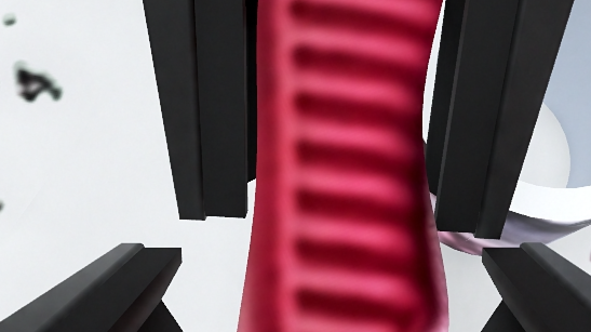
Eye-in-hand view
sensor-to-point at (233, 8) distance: 90 millimeters
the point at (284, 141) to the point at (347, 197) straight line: 15 millimeters
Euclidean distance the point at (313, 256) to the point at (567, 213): 104 millimeters
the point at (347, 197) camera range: 101 millimeters
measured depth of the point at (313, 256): 100 millimeters
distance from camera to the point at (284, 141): 102 millimeters
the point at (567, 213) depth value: 167 millimeters
